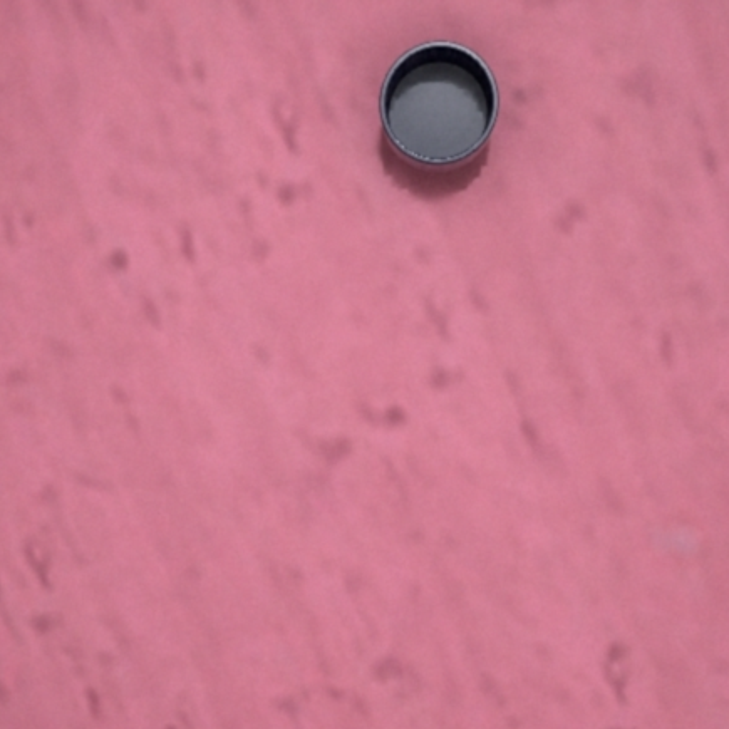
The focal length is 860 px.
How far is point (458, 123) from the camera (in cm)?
13.6
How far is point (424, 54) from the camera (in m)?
0.130
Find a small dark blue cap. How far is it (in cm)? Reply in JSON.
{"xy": [444, 81], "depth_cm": 13.5}
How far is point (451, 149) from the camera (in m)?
0.136
